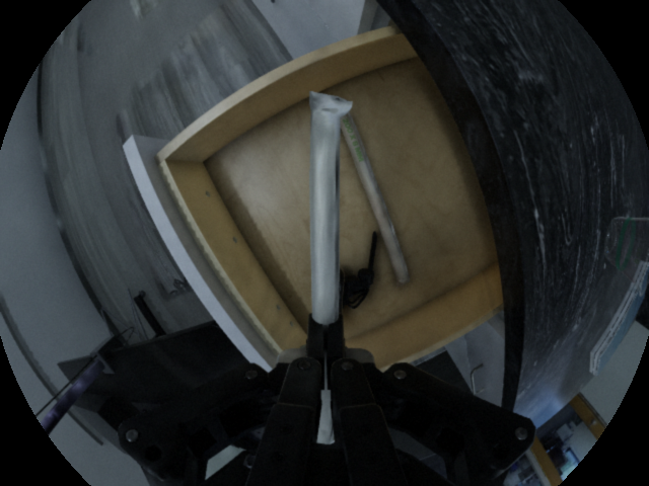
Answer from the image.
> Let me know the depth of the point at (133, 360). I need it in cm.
32.5 cm
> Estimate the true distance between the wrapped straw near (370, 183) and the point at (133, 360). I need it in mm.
557 mm
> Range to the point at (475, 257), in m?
0.295 m
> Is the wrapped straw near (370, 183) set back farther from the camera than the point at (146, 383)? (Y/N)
N
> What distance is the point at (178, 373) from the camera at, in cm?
32.1 cm
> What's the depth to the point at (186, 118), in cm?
86.5 cm
